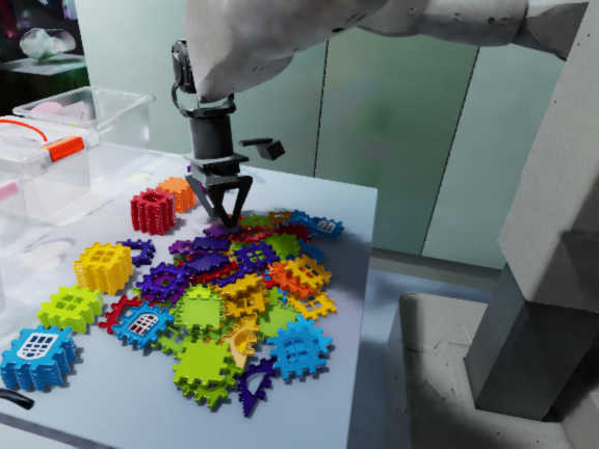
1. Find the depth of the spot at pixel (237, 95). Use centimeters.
123.7 centimetres
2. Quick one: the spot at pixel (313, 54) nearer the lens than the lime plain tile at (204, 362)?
no
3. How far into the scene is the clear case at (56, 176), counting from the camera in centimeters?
62.1 centimetres
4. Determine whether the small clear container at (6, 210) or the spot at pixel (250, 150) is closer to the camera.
the small clear container at (6, 210)
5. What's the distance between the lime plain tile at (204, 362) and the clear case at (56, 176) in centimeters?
41.3 centimetres
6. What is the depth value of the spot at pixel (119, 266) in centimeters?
49.1 centimetres
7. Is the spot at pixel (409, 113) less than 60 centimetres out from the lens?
no
